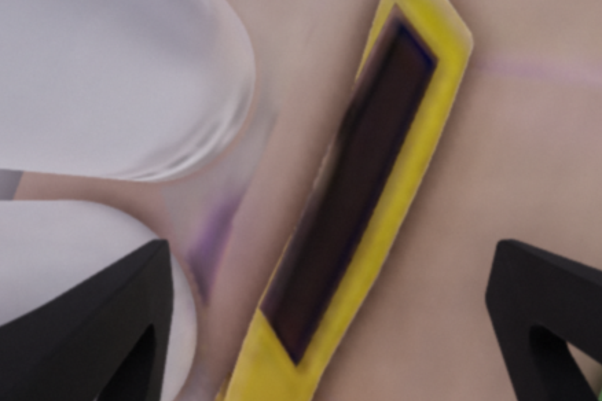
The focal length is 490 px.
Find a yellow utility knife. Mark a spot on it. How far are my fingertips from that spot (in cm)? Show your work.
Where the fingertips would meet: pixel (331, 269), depth ≈ 8.9 cm
Yellow utility knife: pixel (296, 346), depth ≈ 13.2 cm
Forward = object depth - fingertip depth = 13.2 - 8.9 = 4.3 cm
Right of the fingertips ≈ -0.4 cm
Down from the fingertips ≈ 3.1 cm
Straight-line distance = sqrt(forward^2 + right^2 + down^2) = sqrt(4.3^2 + (-0.4)^2 + 3.1^2) = 5.3 cm
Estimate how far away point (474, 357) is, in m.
0.135
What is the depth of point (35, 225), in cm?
11.4
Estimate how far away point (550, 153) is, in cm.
13.6
